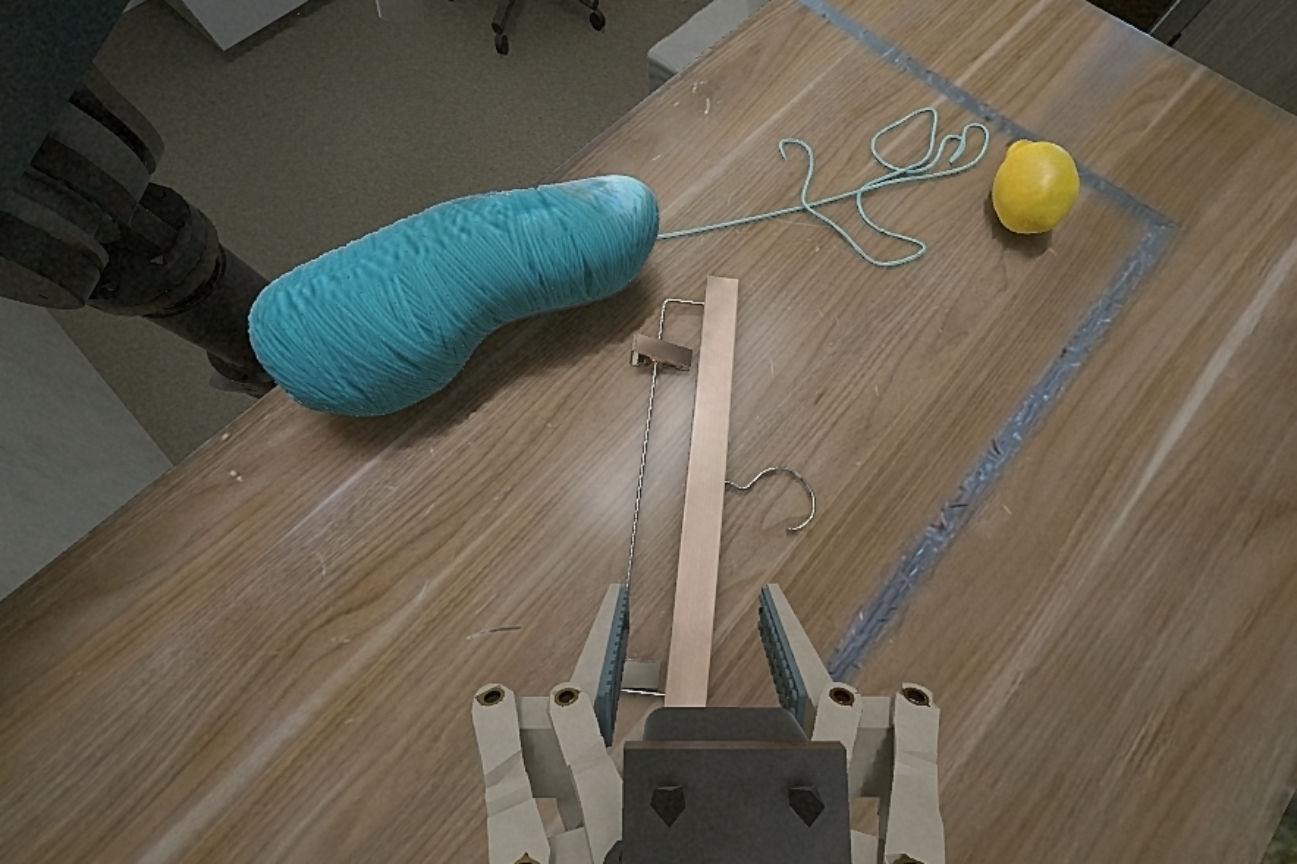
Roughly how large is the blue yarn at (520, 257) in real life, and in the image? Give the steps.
True span ≈ 27.8 cm
Endpoints: (269, 375), (657, 194)
Span in the image = √((657 − 269)² + (375 − 194)²) = 428 px
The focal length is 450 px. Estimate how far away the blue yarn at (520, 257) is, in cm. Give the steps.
Depth = focal length × true span ÷ span in the image = 450 × 27.8 ÷ 428 = 29.2 cm
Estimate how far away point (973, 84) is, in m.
0.47
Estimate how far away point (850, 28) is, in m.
0.49
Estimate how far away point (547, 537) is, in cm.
33.9
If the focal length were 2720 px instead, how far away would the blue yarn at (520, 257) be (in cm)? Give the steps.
Depth = focal length × true span ÷ span in the image = 2720 × 27.8 ÷ 428 = 176.7 cm
